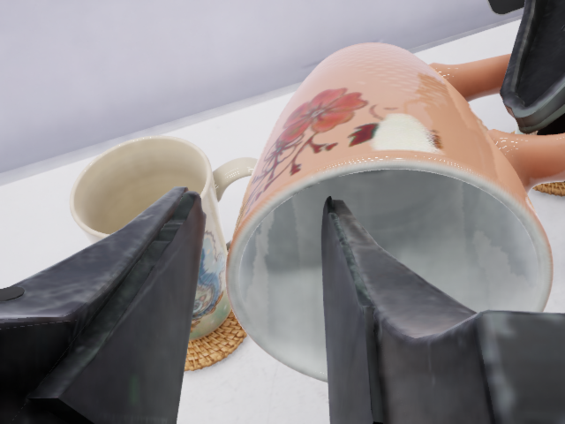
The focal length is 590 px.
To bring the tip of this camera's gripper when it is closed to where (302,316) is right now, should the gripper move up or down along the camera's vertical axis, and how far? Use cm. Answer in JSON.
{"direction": "down", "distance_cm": 4.0}

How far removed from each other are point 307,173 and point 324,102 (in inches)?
1.37

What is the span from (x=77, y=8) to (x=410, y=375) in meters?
0.584

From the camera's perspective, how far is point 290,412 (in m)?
0.417

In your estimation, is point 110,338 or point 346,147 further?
point 346,147

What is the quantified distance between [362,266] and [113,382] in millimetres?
46

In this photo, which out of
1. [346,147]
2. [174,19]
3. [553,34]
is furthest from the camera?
[174,19]

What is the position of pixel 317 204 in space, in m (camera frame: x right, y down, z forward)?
(0.013, -0.003, 0.221)

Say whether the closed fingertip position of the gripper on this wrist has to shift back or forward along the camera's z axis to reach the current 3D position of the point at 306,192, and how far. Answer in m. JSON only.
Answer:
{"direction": "forward", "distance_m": 0.070}

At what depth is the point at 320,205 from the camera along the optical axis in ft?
0.728

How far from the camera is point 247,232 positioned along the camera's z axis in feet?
0.465

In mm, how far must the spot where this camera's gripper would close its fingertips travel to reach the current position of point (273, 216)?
44

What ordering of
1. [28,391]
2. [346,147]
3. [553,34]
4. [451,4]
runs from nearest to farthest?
[28,391]
[346,147]
[553,34]
[451,4]

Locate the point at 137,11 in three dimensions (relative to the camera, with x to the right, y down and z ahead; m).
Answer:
(-0.145, -0.199, 0.586)

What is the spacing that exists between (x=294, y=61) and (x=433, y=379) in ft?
2.167

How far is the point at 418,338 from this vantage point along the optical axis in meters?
0.062

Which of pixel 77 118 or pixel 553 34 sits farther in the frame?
pixel 77 118

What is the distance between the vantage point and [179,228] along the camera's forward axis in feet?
0.411

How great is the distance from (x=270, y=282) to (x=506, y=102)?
85mm

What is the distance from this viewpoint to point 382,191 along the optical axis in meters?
0.232

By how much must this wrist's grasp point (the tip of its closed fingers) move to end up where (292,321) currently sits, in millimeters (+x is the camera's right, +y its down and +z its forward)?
(8, 40, 31)

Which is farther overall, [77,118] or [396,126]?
[77,118]

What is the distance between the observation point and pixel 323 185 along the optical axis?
0.750 ft

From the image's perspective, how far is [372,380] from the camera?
0.267 ft

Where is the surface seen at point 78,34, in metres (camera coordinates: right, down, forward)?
(-0.202, -0.176, 0.581)

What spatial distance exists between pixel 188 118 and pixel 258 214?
56.9 cm

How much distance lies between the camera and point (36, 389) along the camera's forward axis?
0.066 m
